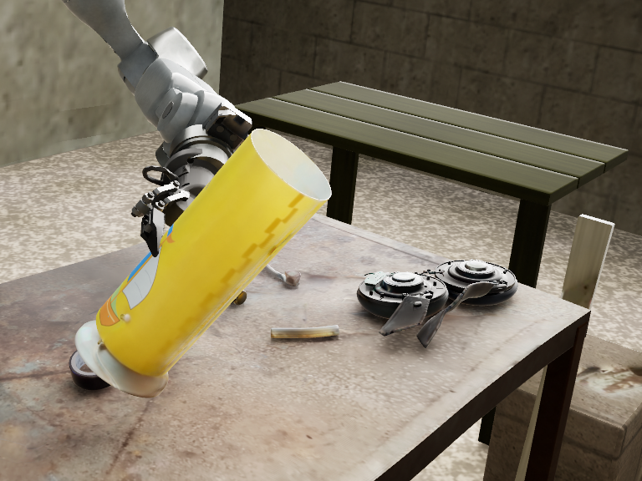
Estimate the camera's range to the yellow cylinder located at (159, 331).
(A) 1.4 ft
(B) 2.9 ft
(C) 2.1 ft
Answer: B
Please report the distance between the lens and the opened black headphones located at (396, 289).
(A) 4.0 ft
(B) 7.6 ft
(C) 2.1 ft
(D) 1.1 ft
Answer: A
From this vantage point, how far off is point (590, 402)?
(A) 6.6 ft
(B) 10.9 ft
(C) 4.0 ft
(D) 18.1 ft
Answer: A
